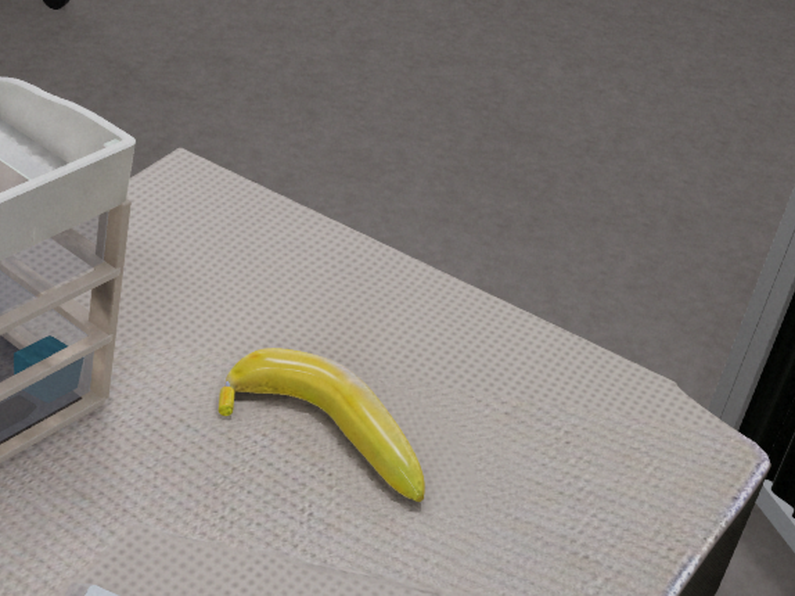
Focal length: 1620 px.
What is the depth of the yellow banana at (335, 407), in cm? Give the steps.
Actual span ≈ 15.7 cm
Opposite edges: (247, 353), (416, 457)
Span in pixels = √((416 - 247)² + (457 - 353)²) = 198 px
Depth = focal length × actual span / span in pixels = 1620 × 15.7 / 198 = 128.5 cm
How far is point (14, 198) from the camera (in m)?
1.053
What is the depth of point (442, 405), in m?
1.294
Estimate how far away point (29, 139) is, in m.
1.199
